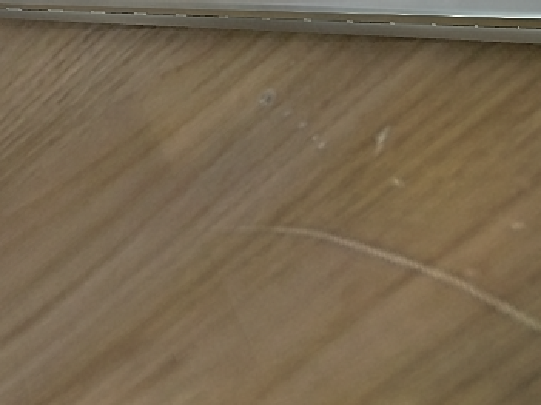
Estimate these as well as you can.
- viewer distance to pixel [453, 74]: 8.6 in
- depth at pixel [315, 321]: 8.4 in
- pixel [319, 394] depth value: 8.1 in
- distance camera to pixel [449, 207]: 8.1 in
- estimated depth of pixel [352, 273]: 8.4 in
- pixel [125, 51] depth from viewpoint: 11.3 in
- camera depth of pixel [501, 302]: 7.5 in
